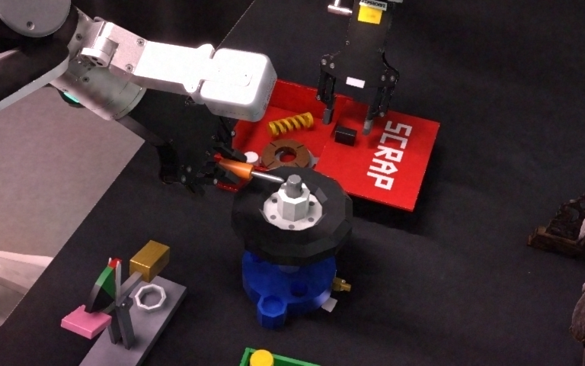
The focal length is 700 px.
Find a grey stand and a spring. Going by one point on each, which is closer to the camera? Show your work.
Grey stand: pixel (131, 325), depth ≈ 66.1 cm
Spring: pixel (272, 128), depth ≈ 88.8 cm
Comparison: 66.1 < 88.8
Answer: grey stand
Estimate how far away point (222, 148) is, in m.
0.645
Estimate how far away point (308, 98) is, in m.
0.915
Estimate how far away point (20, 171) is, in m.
1.875
